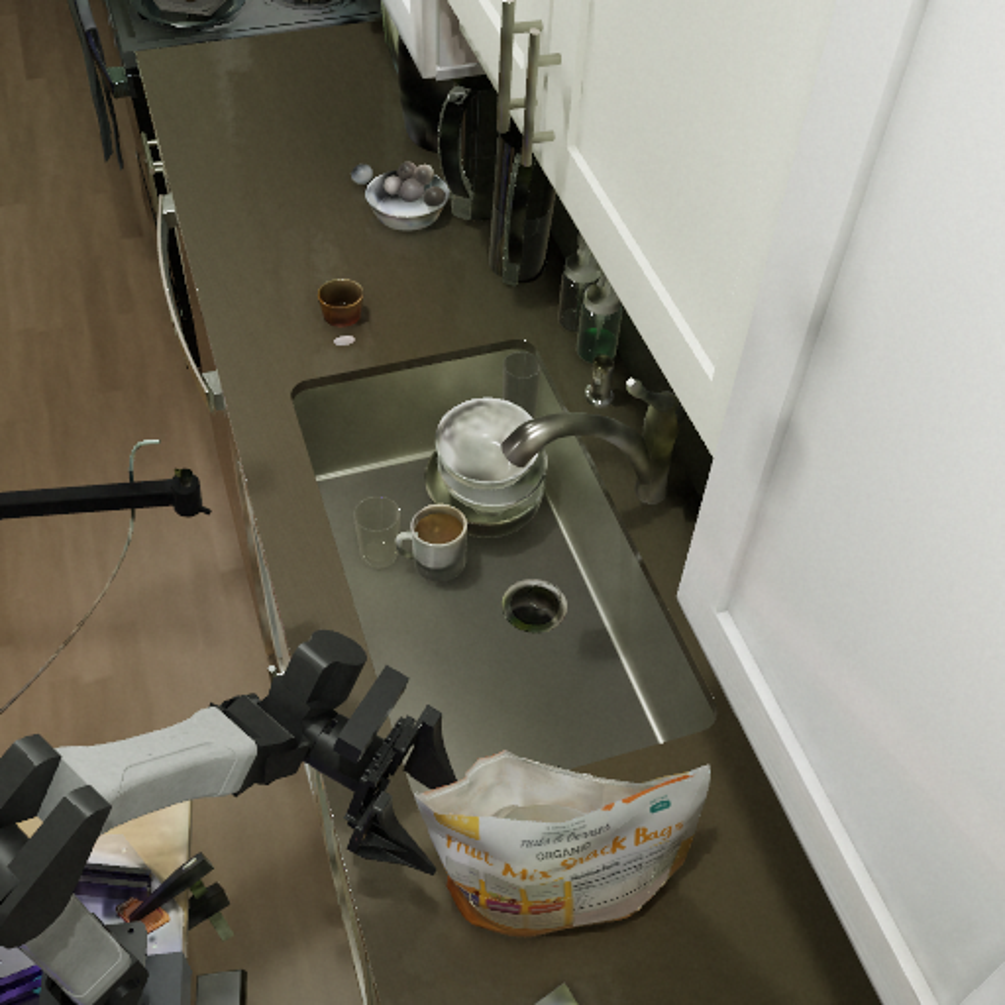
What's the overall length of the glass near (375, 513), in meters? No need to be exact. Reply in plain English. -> From one end to the other, the glass near (375, 513) is roughly 0.1m.
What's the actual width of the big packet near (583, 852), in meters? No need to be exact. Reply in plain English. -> The width of the big packet near (583, 852) is 0.3m.
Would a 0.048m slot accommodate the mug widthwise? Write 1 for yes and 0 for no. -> 0
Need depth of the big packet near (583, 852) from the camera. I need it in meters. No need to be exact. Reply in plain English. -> From the viewpoint of this photo, the big packet near (583, 852) is 1.1m away.
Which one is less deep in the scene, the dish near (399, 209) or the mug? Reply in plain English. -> Of the dish near (399, 209) and the mug, the shallower in depth is the mug.
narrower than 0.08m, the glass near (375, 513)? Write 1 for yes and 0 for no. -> 1
